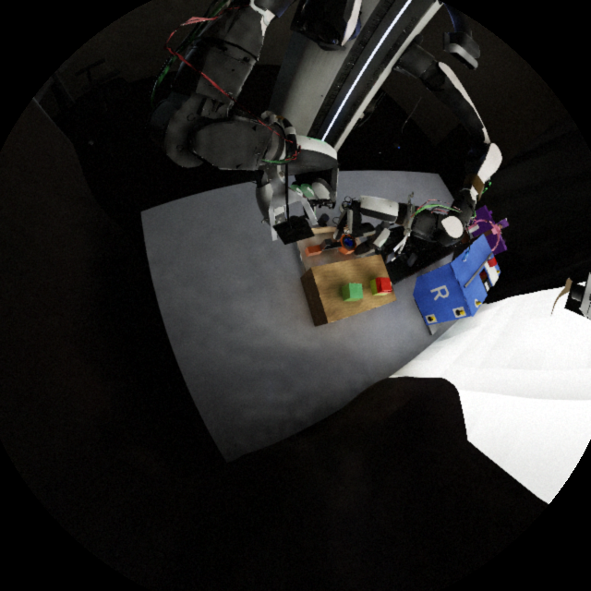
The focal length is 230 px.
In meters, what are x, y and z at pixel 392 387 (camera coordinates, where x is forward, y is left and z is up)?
(0.423, -0.206, -0.195)

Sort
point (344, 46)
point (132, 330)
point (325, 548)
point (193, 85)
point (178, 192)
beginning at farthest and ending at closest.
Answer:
1. point (178, 192)
2. point (132, 330)
3. point (344, 46)
4. point (325, 548)
5. point (193, 85)

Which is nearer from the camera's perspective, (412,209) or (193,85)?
(193,85)

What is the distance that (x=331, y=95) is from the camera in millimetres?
446

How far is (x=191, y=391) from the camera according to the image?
15.04 inches

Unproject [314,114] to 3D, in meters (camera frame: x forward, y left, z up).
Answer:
(0.503, -0.054, 0.521)

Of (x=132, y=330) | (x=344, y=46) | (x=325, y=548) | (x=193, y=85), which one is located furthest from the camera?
(x=132, y=330)

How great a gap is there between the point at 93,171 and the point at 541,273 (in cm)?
278.4

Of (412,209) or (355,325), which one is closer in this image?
(412,209)

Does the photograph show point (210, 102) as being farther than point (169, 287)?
No

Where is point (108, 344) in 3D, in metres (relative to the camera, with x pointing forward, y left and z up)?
(0.464, 0.514, -0.136)

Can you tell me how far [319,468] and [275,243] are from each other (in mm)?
452

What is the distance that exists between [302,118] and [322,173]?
0.406m

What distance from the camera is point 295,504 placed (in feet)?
0.688

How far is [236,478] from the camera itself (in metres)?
0.304

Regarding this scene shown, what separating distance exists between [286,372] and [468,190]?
23.03 inches

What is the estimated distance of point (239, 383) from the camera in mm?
413

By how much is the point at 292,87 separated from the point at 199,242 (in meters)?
0.487

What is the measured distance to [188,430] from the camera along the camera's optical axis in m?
0.528

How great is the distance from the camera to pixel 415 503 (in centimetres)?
14.0

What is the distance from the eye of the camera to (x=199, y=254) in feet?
1.467

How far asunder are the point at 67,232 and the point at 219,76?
573 millimetres

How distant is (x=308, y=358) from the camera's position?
46.4 centimetres
